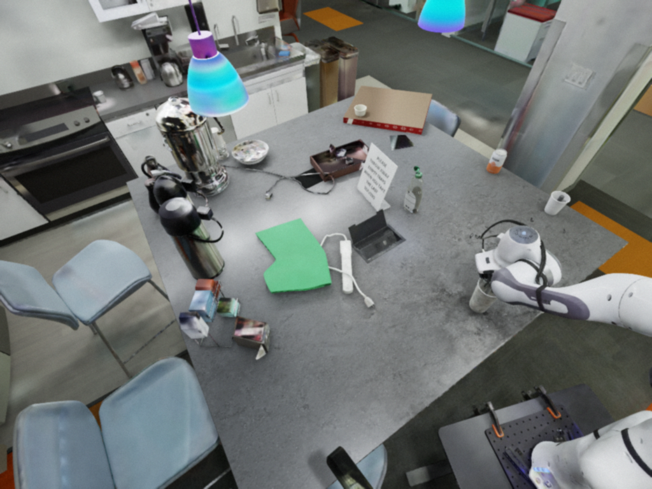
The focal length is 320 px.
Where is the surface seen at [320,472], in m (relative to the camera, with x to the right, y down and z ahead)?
(-0.016, 0.671, 0.954)

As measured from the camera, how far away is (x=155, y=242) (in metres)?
1.533

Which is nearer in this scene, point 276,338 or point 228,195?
point 276,338

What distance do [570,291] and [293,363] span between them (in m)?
0.854

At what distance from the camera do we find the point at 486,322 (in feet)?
4.022

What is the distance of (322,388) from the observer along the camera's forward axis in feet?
3.606

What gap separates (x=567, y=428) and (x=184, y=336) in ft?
4.561

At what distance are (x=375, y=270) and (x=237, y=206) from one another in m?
0.787

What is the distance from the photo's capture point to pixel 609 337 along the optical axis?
7.082 ft

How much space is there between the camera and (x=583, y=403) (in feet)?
3.762

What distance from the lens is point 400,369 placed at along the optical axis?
112.9 cm

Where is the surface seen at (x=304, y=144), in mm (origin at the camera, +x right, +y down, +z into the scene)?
(-131, -617, 1989)

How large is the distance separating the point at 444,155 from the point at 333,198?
731mm

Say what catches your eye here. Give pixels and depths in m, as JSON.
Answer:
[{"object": "flat rectangular box", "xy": [399, 111], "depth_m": 2.101}, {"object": "air pot", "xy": [193, 241], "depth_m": 1.205}, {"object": "coffee urn", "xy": [204, 151], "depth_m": 1.547}, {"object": "light blue seat", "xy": [114, 279], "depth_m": 1.863}]

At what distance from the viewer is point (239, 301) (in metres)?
1.293

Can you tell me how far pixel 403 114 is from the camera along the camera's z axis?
2076 mm

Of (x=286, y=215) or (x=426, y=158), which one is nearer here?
(x=286, y=215)

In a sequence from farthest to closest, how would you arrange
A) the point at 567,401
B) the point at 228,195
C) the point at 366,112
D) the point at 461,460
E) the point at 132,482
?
the point at 366,112 → the point at 228,195 → the point at 132,482 → the point at 567,401 → the point at 461,460
